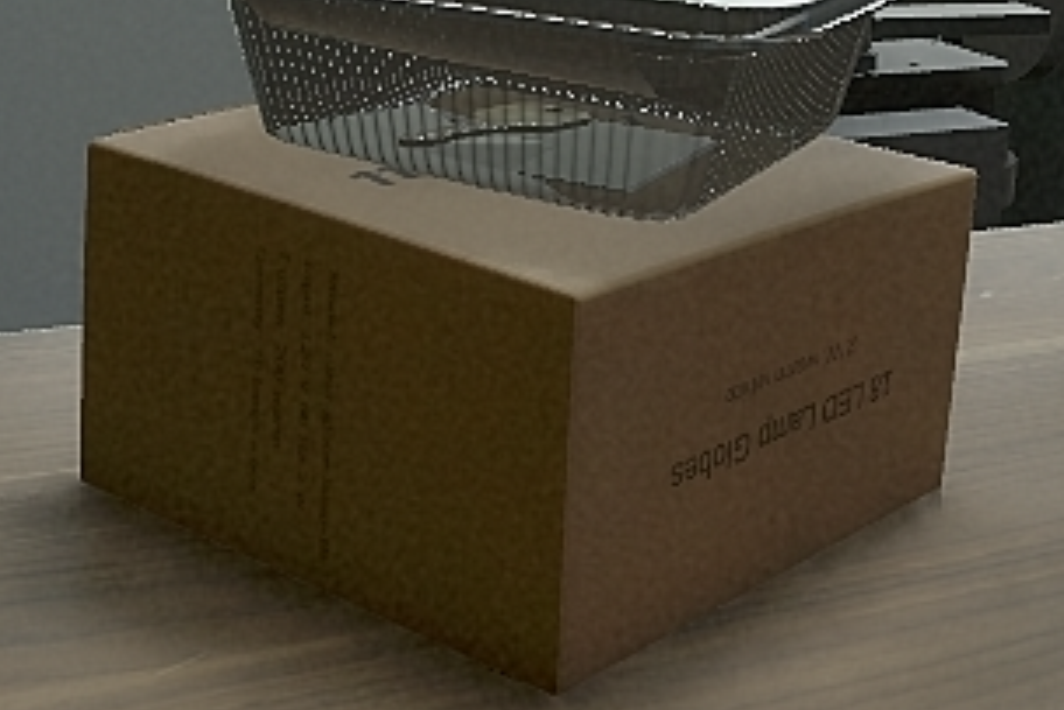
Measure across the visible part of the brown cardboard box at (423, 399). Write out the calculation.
Real span ≈ 21.1 cm
Edge pixels: (81, 379), (948, 431)
Span in the image = √((948 - 81)² + (431 - 379)²) = 869 px
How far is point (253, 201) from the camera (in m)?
0.421
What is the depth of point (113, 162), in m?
0.451
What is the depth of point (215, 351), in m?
0.438
